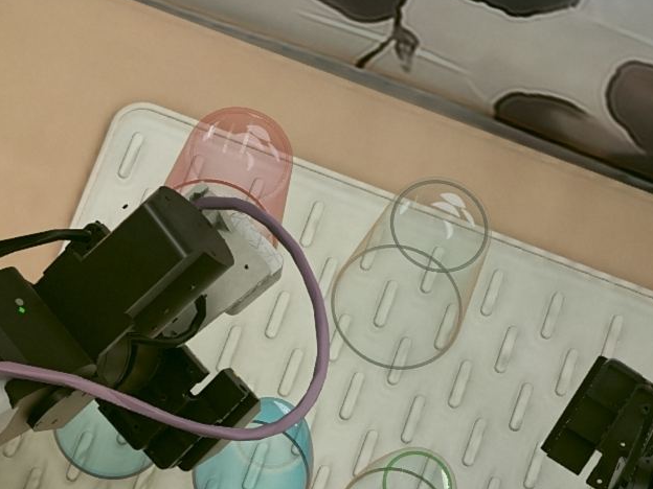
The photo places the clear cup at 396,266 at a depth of 1.94 metres.
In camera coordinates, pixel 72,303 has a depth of 1.69 metres.
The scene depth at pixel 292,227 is 2.08 metres.
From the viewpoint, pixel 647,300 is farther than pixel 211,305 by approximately 0.31 metres.
